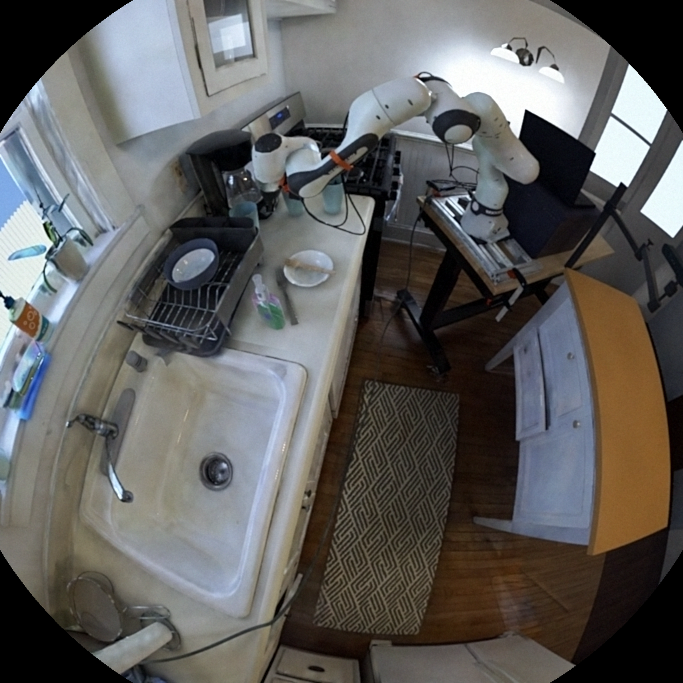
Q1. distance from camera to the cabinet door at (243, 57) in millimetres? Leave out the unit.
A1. 394

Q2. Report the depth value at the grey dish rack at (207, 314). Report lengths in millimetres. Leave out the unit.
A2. 685

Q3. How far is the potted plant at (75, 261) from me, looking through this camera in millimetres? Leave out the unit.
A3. 418

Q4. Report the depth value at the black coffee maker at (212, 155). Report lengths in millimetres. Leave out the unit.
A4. 644

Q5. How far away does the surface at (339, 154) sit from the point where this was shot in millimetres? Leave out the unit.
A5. 526

